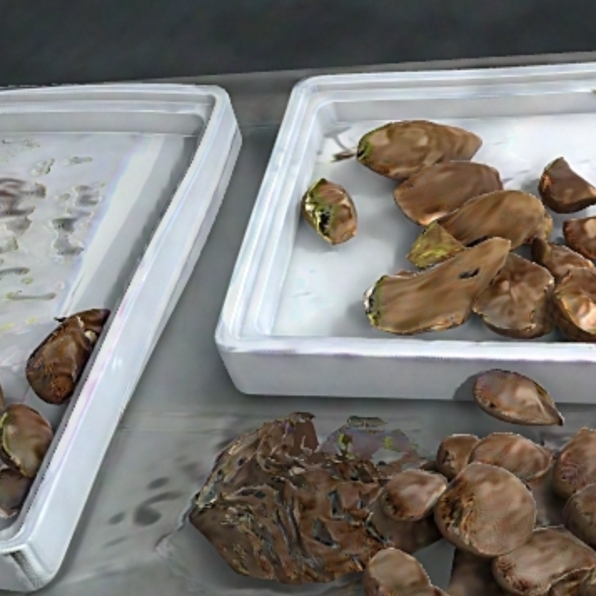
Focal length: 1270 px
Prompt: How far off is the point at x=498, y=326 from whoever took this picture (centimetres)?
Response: 84.2 cm

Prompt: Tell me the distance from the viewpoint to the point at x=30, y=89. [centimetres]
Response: 114.7 cm

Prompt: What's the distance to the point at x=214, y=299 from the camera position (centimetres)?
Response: 98.7 cm

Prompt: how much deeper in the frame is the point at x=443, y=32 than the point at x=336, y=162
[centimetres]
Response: 146.1 cm

